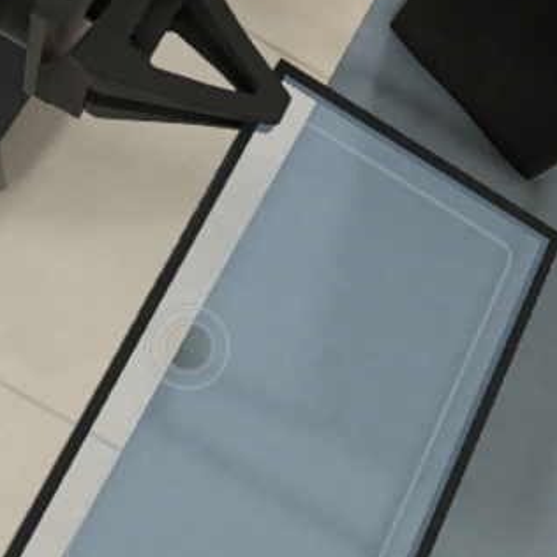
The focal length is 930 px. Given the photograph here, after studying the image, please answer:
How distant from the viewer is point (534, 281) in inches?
16.20

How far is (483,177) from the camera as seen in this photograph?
60.3 cm

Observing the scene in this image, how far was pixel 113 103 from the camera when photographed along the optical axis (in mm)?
378

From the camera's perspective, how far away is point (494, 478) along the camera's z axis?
1.868ft

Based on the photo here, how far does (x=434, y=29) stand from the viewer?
0.56 meters

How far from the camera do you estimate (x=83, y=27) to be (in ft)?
3.63

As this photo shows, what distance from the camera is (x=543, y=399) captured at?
23.08 inches

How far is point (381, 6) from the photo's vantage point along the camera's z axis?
60.6 centimetres

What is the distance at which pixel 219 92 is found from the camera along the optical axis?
369 mm
